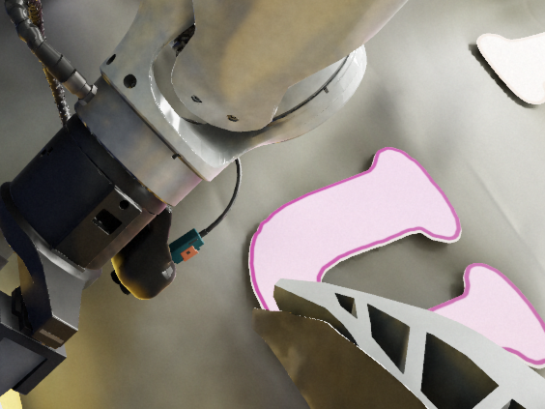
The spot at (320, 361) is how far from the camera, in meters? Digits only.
0.094
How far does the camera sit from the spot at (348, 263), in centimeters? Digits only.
72.6
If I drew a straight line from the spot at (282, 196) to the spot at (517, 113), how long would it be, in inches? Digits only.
18.9
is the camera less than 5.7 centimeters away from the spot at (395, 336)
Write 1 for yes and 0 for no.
0
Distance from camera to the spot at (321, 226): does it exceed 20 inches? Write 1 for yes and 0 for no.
1
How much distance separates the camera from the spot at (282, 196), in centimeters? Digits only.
77.1
